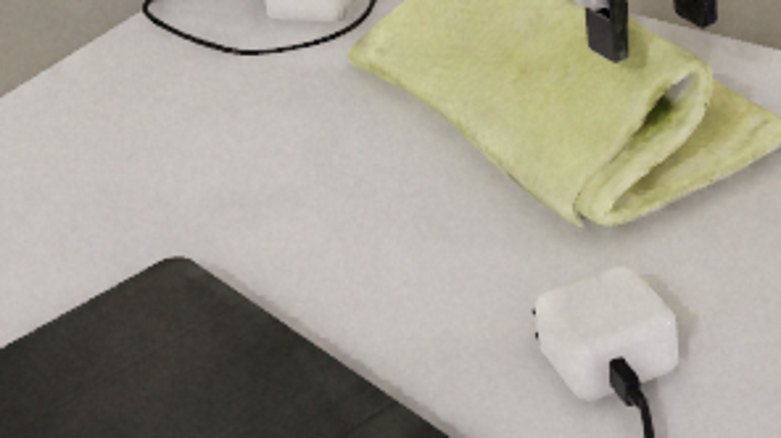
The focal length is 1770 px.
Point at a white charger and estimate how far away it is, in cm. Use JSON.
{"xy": [576, 323], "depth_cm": 68.2}
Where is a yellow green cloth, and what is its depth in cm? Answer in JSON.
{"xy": [521, 64], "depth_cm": 82.5}
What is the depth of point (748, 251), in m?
0.754
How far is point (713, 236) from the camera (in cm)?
76.6
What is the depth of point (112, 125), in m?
0.888
